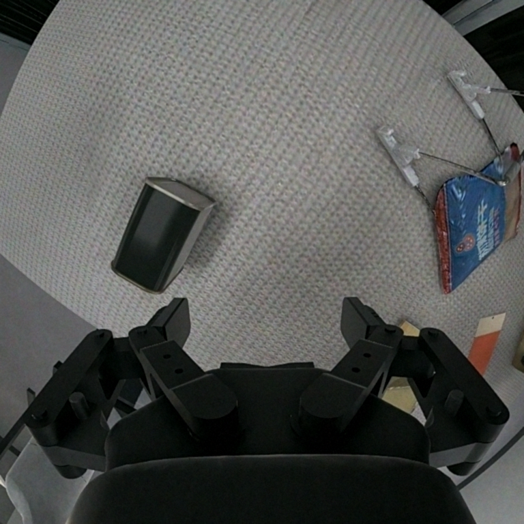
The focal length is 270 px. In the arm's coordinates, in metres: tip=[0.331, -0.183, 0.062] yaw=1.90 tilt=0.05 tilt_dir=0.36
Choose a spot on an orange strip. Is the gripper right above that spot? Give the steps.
Orange strip: pixel (482, 340)
Going straight down, the gripper lands at: (264, 245)
Error right in the image ≈ 0.369 m
Error up in the image ≈ -0.158 m
Image right, in the arm's axes = (cos(yaw), sin(yaw)) = (cos(1.90), sin(1.90)) = (-0.323, 0.946)
Image up, in the arm's axes = (-sin(yaw), cos(yaw)) = (-0.946, -0.323)
Move = error right × image right + error up × image up = 0.369 × (-0.323, 0.946) + (-0.158) × (-0.946, -0.323) = (0.030, 0.400) m
Goal = tip + move = (0.331, -0.183) + (0.030, 0.400) = (0.361, 0.217) m
Distance to move = √(0.030² + 0.400²) = 0.401 m
Lined up (within 0.02 m)? 0.401 ≥ 0.02, so no
